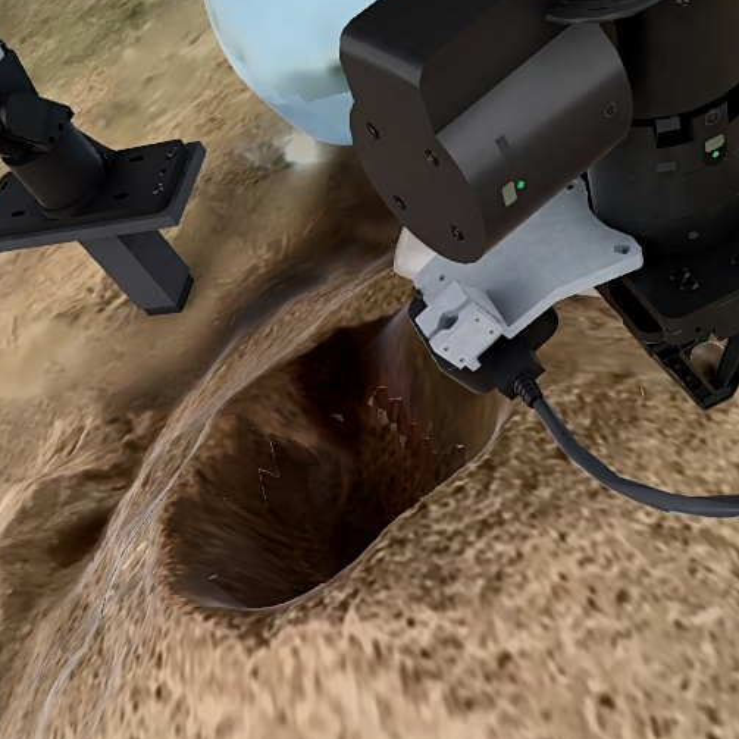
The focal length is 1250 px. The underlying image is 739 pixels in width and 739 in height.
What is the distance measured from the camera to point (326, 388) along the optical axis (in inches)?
31.99

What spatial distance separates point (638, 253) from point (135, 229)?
653mm

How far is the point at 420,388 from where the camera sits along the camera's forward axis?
73.1 centimetres

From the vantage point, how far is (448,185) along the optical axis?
0.344 m

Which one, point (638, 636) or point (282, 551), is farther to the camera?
point (282, 551)

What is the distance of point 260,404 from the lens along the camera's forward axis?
797mm

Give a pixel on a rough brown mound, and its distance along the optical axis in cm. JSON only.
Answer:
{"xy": [177, 578], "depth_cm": 62.8}

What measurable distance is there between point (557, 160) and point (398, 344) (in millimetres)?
407

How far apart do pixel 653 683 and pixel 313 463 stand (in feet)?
1.015

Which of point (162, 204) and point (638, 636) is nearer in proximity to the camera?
point (638, 636)

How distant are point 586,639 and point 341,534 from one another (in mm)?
253

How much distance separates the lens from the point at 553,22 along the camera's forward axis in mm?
342

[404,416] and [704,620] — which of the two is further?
[404,416]

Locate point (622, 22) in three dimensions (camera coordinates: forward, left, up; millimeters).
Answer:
(365, -72, 98)

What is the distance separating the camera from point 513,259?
1.431 feet

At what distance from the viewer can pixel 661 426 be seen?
627 mm

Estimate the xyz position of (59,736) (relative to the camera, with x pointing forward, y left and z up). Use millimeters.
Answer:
(661, 169, -200)

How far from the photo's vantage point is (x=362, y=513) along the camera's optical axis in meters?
0.778
